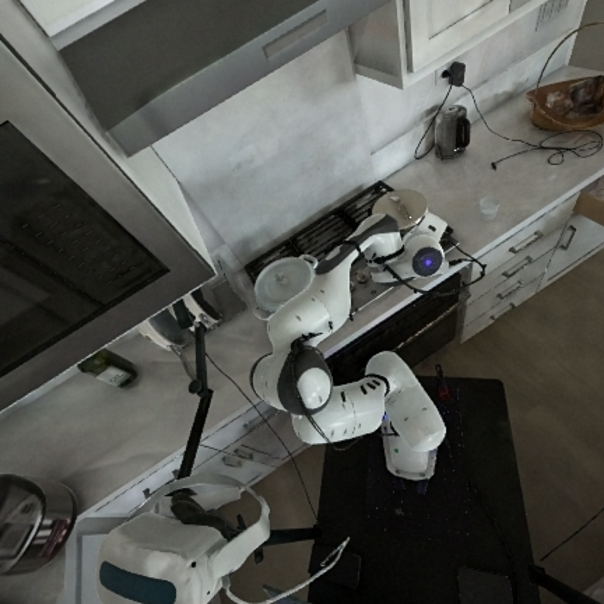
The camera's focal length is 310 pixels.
> How far apart, point to point, are the steel electric kettle at (448, 133) and the drawer at (525, 278) (centimeters)? No need to be exact.
82
> For this image, is pixel (39, 189) less than 100 cm away from the camera? (yes/no)
yes
> Give me the range from the camera to the steel electric kettle at (448, 133). I need it in centimeters. No need to be exact.
134
> What distance is the drawer at (525, 278) from the camera at (centimeters)? No need to be exact.
154
> Would pixel (558, 495) be farther from the viewpoint than pixel (243, 400)? (yes/no)
yes
